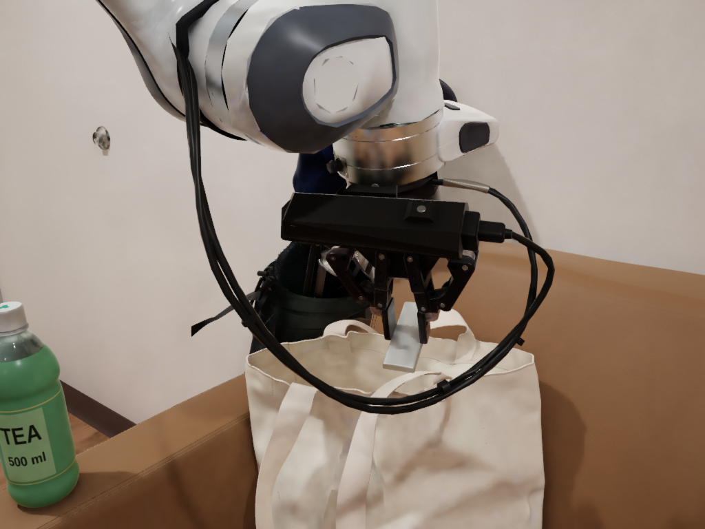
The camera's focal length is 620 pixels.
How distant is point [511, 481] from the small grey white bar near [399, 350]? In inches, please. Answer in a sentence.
The distance of the small grey white bar near [399, 350] from point [511, 481] is about 9.0 inches.

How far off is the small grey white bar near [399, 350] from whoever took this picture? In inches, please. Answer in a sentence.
From the viewpoint of this photo, the small grey white bar near [399, 350] is 22.9 inches away.

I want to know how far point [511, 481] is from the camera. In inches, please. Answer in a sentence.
The distance from the camera to point [511, 481] is 26.9 inches.

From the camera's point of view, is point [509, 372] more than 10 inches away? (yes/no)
Yes

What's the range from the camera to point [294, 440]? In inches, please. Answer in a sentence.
By my estimate, point [294, 440] is 27.1 inches from the camera.

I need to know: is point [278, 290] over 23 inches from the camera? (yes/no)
Yes

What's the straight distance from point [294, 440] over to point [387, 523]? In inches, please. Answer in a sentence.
The real-world distance between point [294, 440] and point [387, 523] is approximately 5.8 inches.

